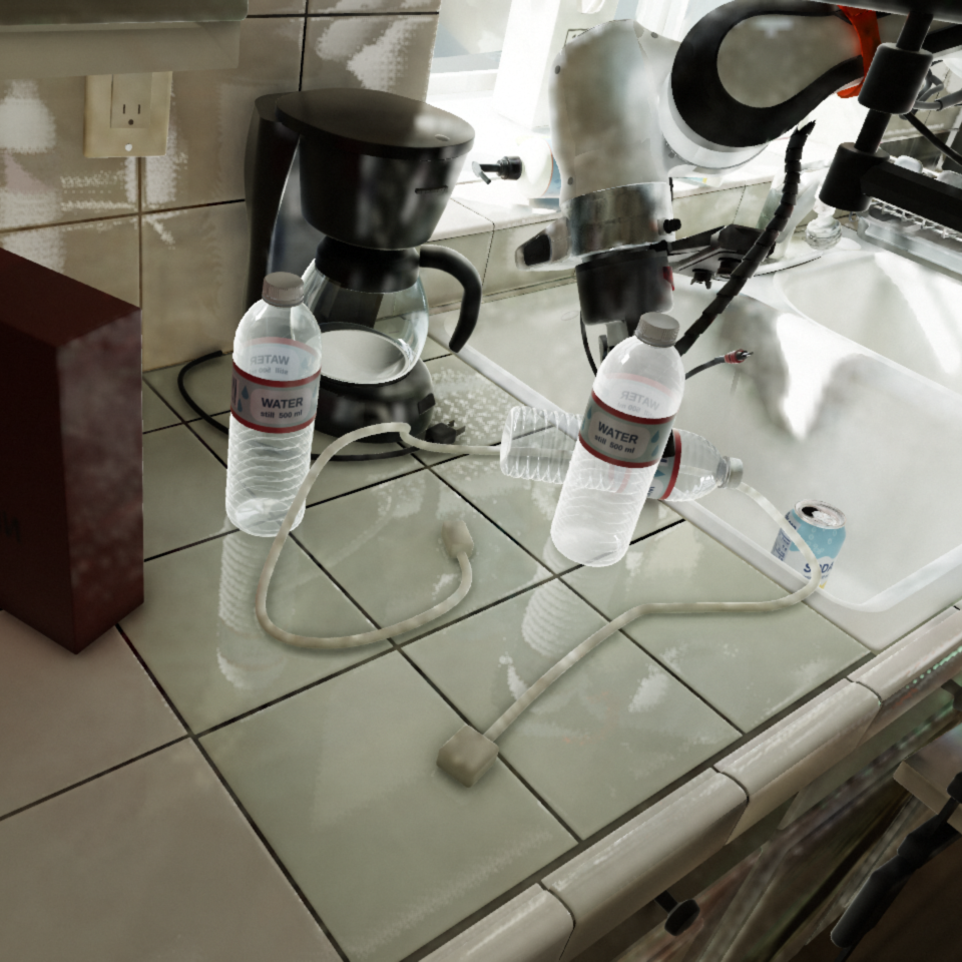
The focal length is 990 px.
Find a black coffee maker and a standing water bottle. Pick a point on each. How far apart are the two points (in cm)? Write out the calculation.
Black coffee maker: at (383, 178), depth ≈ 74.0 cm
Standing water bottle: at (608, 490), depth ≈ 71.5 cm
Offset across the image ≈ 28.4 cm
Depth offset = 74.0 - 71.5 = 2.5 cm
Straight-line distance = sqrt(offset across the image^2 + depth offset^2) = sqrt(28.4^2 + 2.5^2) = 28.5 cm
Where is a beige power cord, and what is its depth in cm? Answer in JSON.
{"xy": [461, 762], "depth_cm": 57.6}
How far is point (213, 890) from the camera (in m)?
0.511
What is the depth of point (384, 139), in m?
0.728
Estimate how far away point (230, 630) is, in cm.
66.2
